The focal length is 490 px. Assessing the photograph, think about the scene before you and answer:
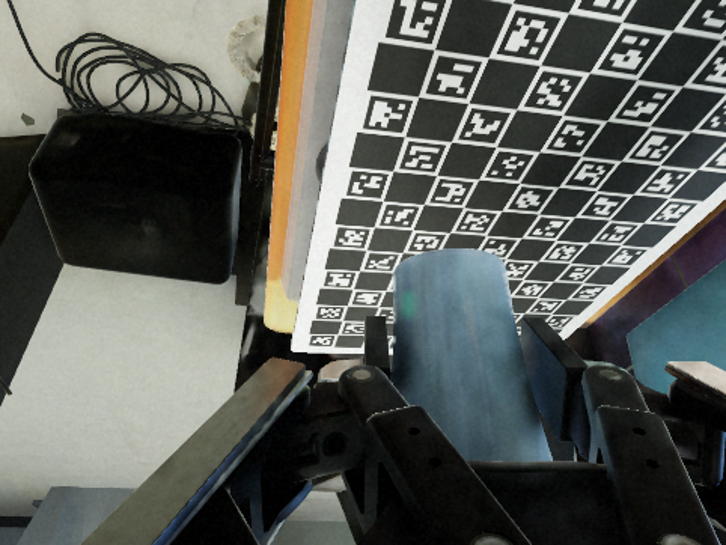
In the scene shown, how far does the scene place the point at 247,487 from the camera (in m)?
0.10

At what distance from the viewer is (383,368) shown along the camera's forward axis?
131 millimetres

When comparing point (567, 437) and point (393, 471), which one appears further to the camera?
point (567, 437)

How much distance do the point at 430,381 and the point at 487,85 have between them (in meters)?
0.11

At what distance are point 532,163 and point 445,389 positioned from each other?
12.0cm

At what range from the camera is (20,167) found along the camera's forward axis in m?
0.91

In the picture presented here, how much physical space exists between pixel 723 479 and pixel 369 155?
15.1cm

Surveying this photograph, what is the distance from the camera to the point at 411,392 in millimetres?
144

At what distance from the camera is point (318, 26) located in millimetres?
192

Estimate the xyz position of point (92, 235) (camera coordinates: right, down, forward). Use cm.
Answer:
(-53.5, -7.7, 97.8)

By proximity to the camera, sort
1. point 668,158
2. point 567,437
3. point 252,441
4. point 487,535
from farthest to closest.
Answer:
point 668,158
point 567,437
point 252,441
point 487,535

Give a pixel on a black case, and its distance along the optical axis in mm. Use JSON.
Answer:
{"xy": [98, 208], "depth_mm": 910}

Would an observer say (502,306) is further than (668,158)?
No

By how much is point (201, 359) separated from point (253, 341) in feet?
3.63

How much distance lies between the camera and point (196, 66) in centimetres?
82.7

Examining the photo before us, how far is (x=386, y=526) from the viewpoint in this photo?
84 mm

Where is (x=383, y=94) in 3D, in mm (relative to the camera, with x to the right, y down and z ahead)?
(8, -67, 176)

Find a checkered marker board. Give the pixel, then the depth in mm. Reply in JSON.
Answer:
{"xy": [642, 80], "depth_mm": 177}

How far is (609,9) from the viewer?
15.3 cm
